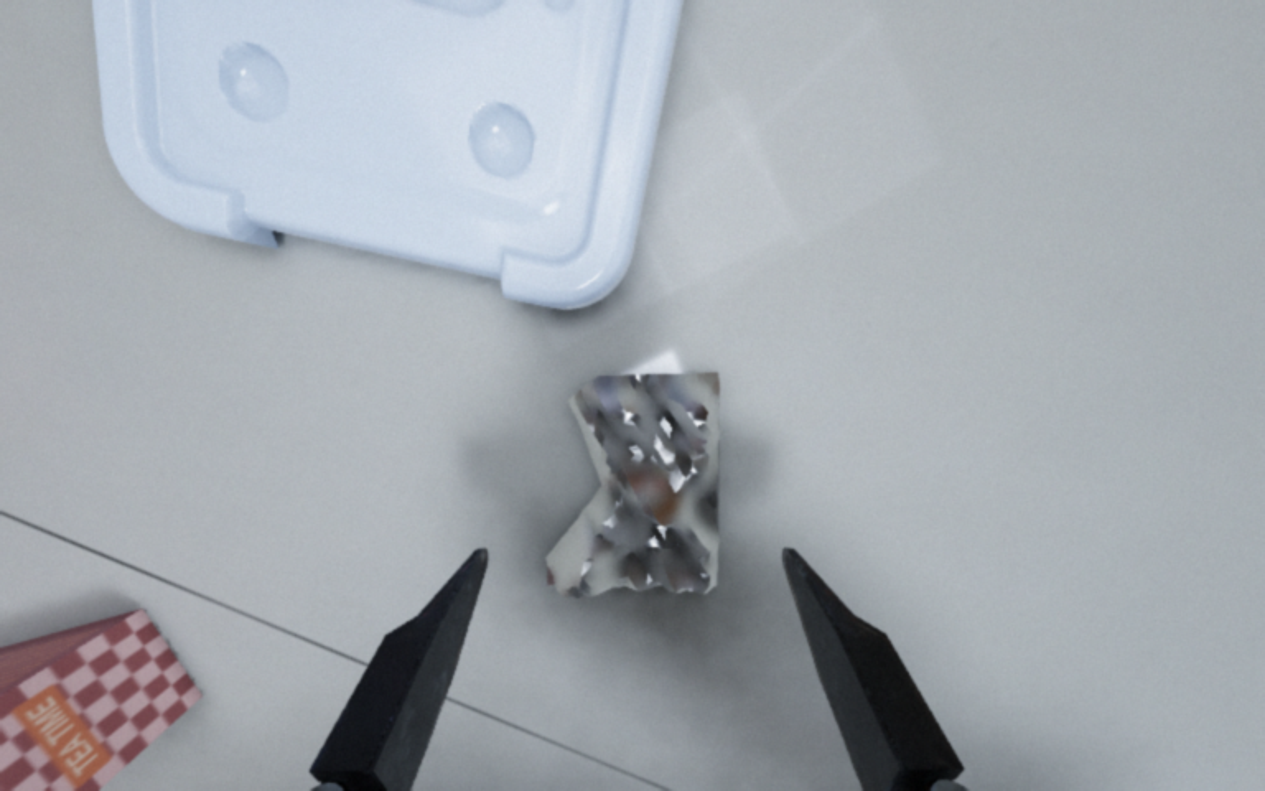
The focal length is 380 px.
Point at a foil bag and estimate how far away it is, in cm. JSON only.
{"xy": [656, 529], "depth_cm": 19.0}
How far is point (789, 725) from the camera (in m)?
0.22
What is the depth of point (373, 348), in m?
0.17
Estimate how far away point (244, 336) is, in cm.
17.3
